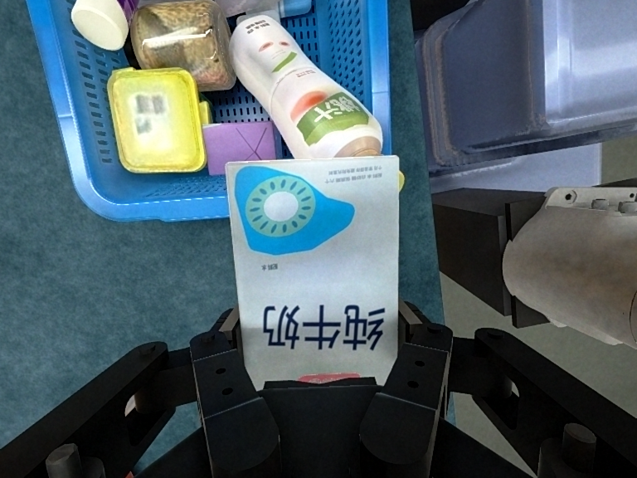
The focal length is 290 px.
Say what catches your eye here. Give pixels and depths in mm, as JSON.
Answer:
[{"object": "blue basket", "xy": [126, 191], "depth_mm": 266}, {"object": "white bottle", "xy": [339, 123], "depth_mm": 195}]

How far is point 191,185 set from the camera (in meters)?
0.291

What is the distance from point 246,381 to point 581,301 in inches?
13.82

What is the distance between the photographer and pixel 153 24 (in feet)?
0.816

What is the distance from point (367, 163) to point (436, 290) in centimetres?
32.6

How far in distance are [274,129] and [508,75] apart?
1.003 feet

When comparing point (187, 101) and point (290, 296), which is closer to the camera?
point (290, 296)

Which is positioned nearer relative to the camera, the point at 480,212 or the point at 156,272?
the point at 156,272

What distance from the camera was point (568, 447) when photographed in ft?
0.197

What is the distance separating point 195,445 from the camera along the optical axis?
6.1 cm

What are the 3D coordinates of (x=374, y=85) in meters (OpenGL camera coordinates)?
(0.045, 0.122, -0.233)

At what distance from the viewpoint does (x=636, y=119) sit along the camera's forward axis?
1.100 ft

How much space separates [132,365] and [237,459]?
0.196ft

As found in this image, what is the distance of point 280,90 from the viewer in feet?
0.755

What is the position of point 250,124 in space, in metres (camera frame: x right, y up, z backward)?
(-0.062, 0.105, -0.266)

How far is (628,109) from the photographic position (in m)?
0.322

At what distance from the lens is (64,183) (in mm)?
344

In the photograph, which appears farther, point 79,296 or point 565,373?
point 79,296
